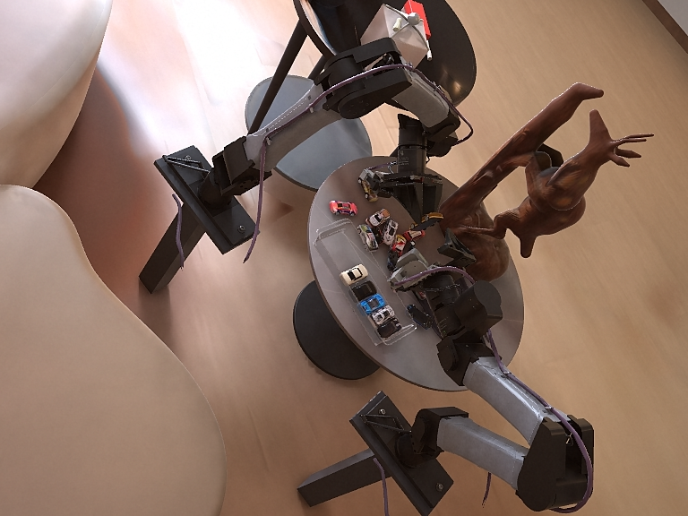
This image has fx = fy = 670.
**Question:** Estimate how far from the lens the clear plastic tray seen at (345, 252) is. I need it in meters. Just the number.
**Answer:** 1.43

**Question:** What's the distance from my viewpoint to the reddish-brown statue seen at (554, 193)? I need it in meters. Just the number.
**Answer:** 1.35

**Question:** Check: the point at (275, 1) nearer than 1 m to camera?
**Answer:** no

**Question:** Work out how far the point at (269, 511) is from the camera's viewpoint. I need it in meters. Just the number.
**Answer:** 1.50

